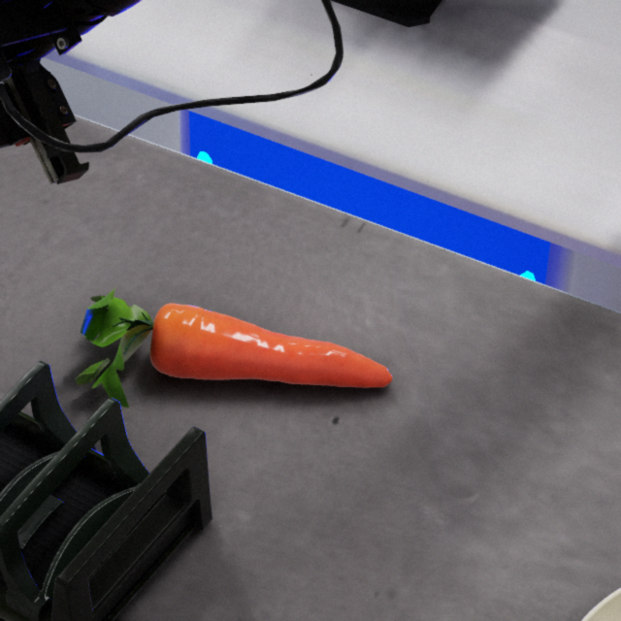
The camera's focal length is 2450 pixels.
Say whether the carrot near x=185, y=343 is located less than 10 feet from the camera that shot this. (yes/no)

yes

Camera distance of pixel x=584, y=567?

Close to 4.3 feet.

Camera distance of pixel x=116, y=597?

Roughly 4.2 feet from the viewpoint.

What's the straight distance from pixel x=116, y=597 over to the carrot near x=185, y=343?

My estimate is 0.5 feet.

